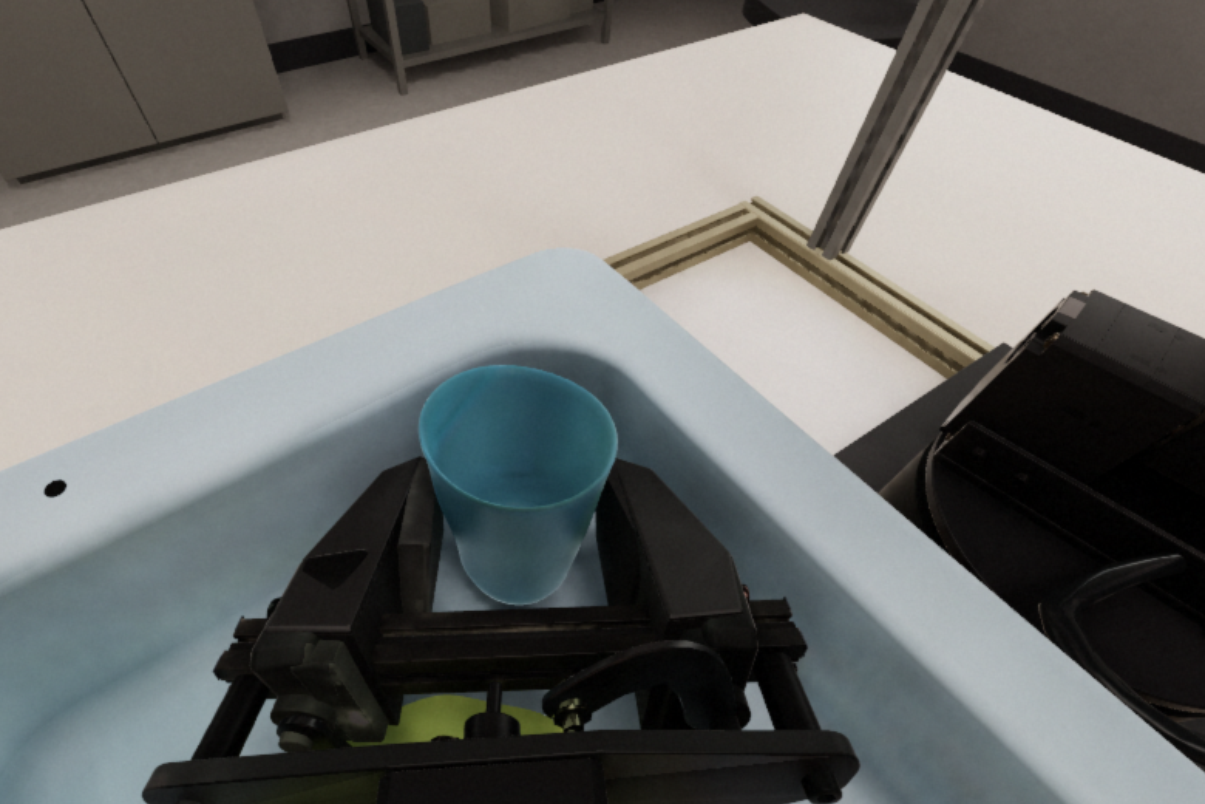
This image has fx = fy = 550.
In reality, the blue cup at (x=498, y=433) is 3 centimetres wide.
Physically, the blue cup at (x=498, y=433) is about 5 centimetres in length.
